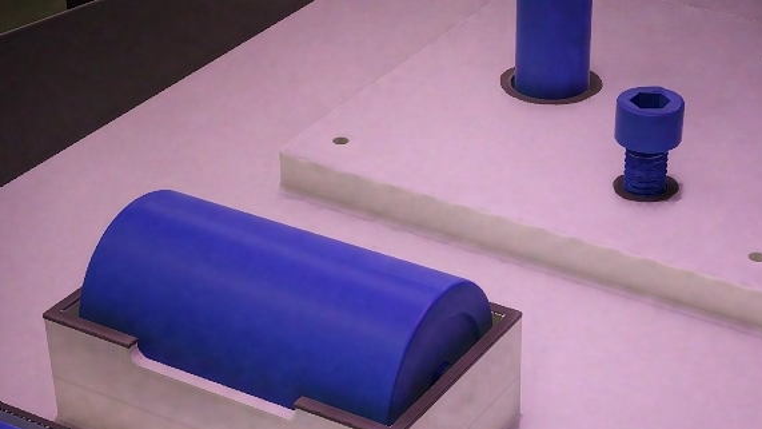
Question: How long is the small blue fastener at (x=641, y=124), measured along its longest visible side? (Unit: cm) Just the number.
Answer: 2.1

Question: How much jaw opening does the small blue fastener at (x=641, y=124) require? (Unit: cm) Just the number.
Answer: 1.2

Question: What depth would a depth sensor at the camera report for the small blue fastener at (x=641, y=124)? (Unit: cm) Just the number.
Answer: 32.7

